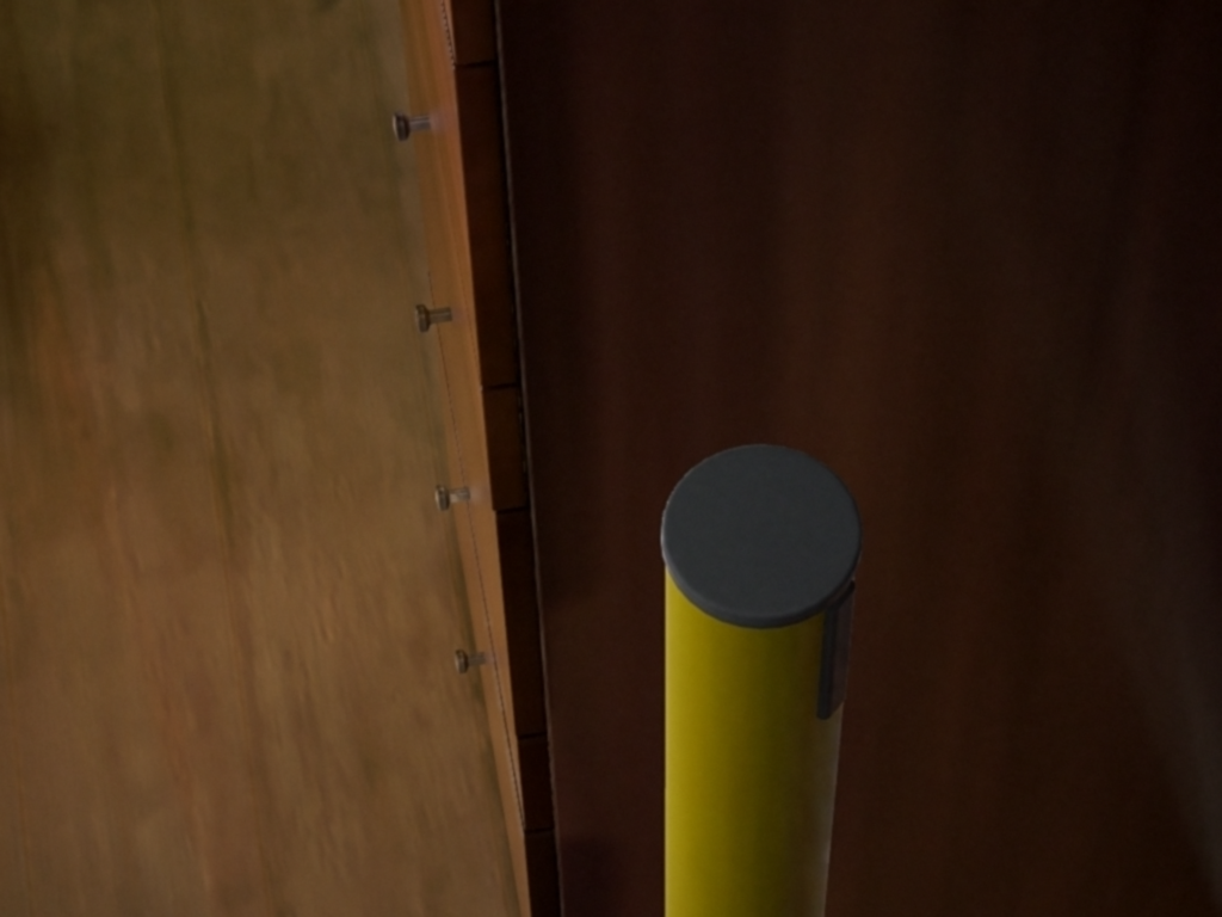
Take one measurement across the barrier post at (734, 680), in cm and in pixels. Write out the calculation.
True size ≈ 6.6 cm
Opposite edges: (665, 680), (846, 680)
Size in the image = 846 - 665 = 181 px
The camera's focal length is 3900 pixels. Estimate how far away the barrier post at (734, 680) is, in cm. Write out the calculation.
Depth = focal length * true size / size in the image = 3900 * 6.6 / 181 = 142.2 cm
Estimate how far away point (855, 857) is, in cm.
209.4
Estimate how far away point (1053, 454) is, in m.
1.743
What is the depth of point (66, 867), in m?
2.336
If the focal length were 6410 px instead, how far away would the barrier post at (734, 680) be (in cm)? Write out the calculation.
Depth = focal length * true size / size in the image = 6410 * 6.6 / 181 = 233.7 cm
